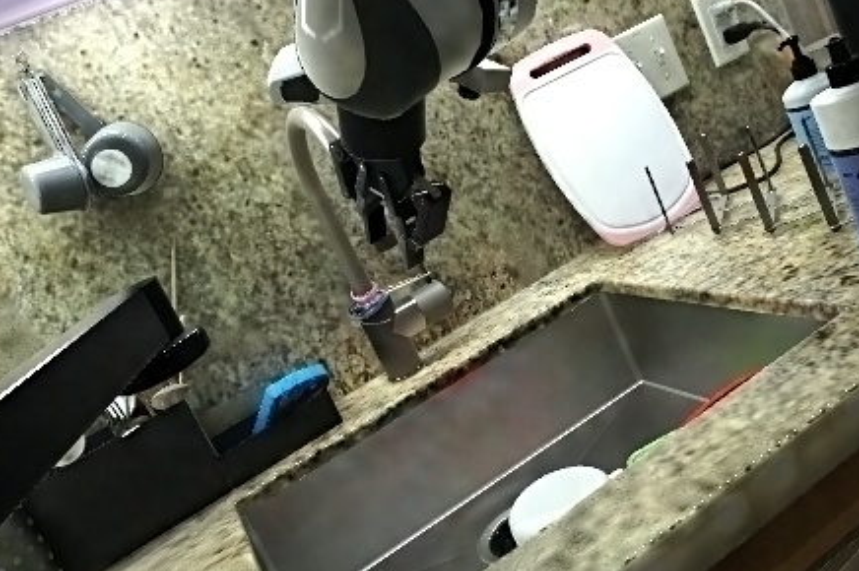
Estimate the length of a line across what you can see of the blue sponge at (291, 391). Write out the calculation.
Real size ≈ 9.2 cm
Endpoints: (258, 413), (326, 370)
Size in pixels = √((326 − 258)² + (413 − 370)²) = 80 px
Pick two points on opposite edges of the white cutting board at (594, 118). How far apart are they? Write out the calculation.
Real size ≈ 29.9 cm
Endpoints: (549, 44), (660, 228)
Size in pixels = √((660 − 549)² + (228 − 44)²) = 215 px
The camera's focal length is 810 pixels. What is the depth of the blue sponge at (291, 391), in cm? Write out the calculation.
Distance = focal length × real size ÷ size in pixels = 810 × 9.2 ÷ 80 = 93.1 cm
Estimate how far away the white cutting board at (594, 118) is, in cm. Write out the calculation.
Distance = focal length × real size ÷ size in pixels = 810 × 29.9 ÷ 215 = 112.6 cm
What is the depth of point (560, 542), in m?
0.552
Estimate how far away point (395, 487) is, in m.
0.942
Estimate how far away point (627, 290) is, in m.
0.987
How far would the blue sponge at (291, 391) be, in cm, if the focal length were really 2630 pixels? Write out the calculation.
Distance = focal length × real size ÷ size in pixels = 2630 × 9.2 ÷ 80 = 302.4 cm
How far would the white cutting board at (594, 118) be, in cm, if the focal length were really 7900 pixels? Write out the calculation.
Distance = focal length × real size ÷ size in pixels = 7900 × 29.9 ÷ 215 = 1098.7 cm
